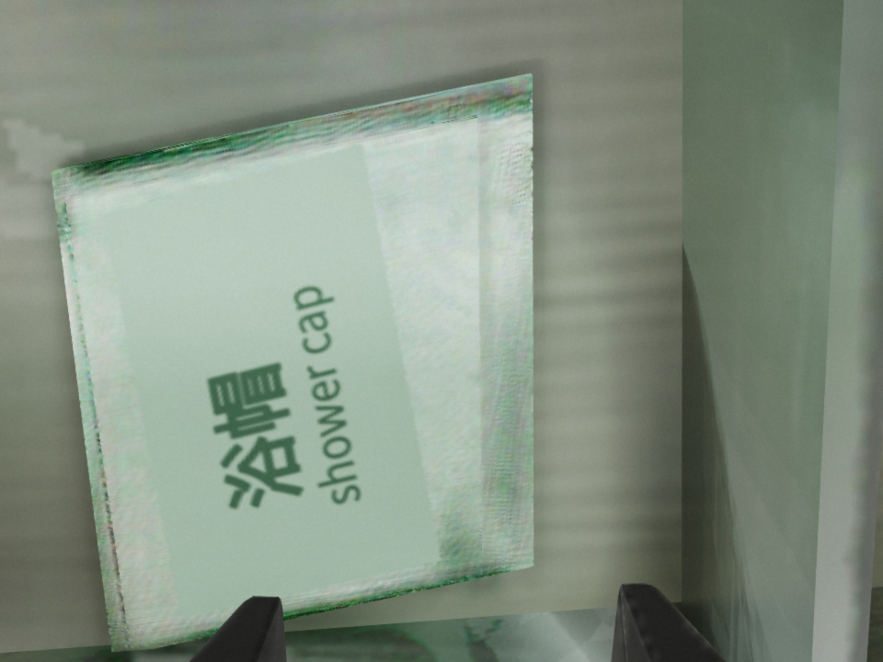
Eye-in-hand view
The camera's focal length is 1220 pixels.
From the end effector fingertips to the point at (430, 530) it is 120 mm.
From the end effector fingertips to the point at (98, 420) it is 130 mm.
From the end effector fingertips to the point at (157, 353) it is 122 mm.
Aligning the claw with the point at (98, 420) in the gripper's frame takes 64 mm left and 46 mm down.
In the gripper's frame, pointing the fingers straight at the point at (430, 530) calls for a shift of 3 mm left and 67 mm down.
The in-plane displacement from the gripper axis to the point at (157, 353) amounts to 52 mm left and 33 mm down.
